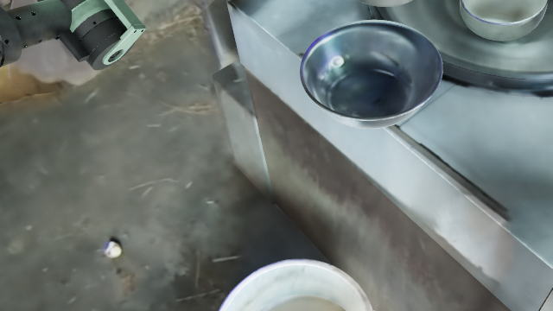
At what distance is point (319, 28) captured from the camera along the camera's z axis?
103.6 centimetres

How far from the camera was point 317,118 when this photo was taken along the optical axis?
1.077 meters

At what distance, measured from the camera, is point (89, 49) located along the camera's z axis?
2.282ft

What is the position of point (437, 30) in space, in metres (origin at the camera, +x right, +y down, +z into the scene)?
(0.278, -0.216, 1.001)

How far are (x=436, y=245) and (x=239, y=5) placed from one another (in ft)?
1.864

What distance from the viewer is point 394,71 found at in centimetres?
94.4

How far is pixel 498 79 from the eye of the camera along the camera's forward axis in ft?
2.855

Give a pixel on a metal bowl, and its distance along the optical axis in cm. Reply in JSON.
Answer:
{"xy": [385, 87], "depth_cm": 92.7}

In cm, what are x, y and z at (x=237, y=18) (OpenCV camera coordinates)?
(-7.7, -26.8, 113.6)

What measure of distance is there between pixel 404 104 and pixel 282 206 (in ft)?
2.710

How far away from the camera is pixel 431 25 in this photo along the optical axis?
1.010 meters

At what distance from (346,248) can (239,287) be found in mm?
323

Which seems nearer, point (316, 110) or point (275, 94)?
point (316, 110)

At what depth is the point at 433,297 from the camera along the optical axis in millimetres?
1108

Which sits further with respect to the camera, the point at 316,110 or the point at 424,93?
the point at 316,110

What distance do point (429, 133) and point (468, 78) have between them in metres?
0.114

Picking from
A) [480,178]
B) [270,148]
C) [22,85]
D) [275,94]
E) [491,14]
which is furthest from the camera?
[22,85]

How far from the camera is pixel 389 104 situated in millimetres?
905
